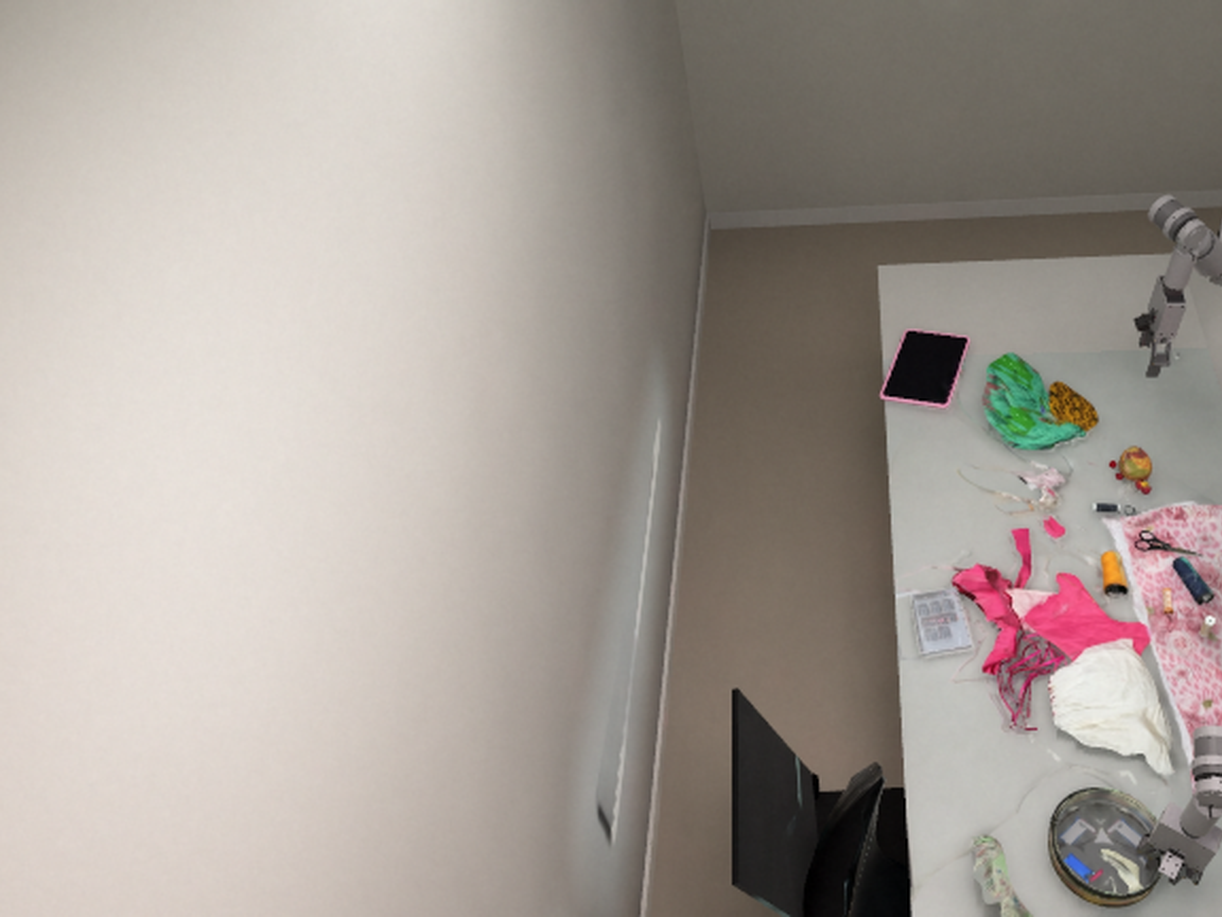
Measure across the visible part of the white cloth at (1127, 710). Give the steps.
Physical size ≈ 19.8 cm
Endpoints: (1069, 732), (1160, 699)
Apparent size = √((1160 − 1069)² + (732 − 699)²) = 97 px
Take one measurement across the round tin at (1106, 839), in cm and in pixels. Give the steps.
Physical size ≈ 20.6 cm
Endpoints: (1106, 788), (1106, 907)
Apparent size = 907 − 788 = 119 px
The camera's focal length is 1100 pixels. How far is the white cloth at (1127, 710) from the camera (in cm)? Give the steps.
Distance from the camera = focal length × physical size ÷ apparent size = 1100 × 19.8 ÷ 97 = 224.5 cm
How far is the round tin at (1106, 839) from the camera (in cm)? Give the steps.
Distance from the camera = focal length × physical size ÷ apparent size = 1100 × 20.6 ÷ 119 = 190.4 cm
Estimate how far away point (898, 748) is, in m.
2.934
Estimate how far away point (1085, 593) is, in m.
2.308
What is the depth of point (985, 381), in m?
2.718
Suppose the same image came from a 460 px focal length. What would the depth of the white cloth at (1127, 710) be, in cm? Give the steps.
Distance from the camera = focal length × physical size ÷ apparent size = 460 × 19.8 ÷ 97 = 93.9 cm
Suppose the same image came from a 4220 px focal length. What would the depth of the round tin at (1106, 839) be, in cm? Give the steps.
Distance from the camera = focal length × physical size ÷ apparent size = 4220 × 20.6 ÷ 119 = 730.5 cm
